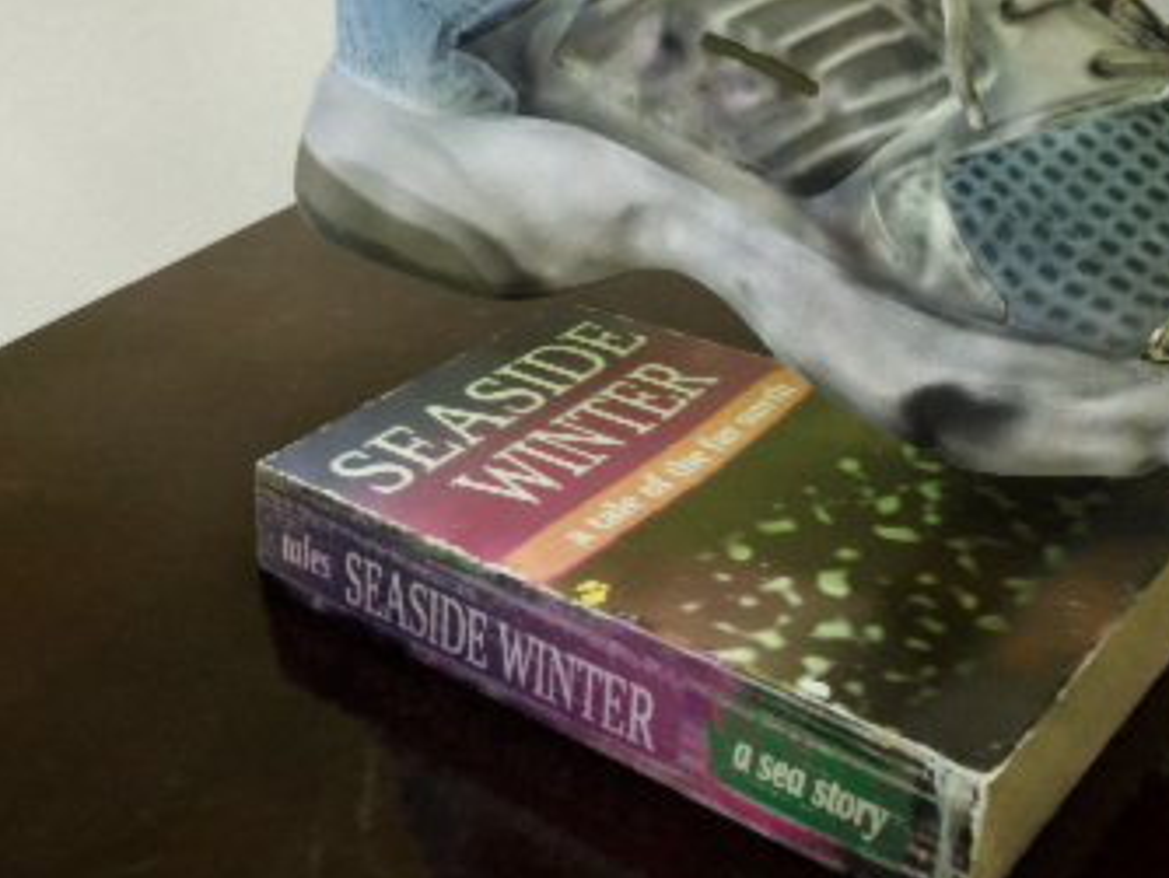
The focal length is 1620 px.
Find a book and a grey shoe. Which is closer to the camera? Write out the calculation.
Book: pixel (582, 522), depth: about 32.5 cm
Grey shoe: pixel (869, 173), depth: about 27.6 cm
Depths: 27.6 < 32.5
Closer to the camera: grey shoe
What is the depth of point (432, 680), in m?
0.33
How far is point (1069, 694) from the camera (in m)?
0.28
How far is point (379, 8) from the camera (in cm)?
34.8
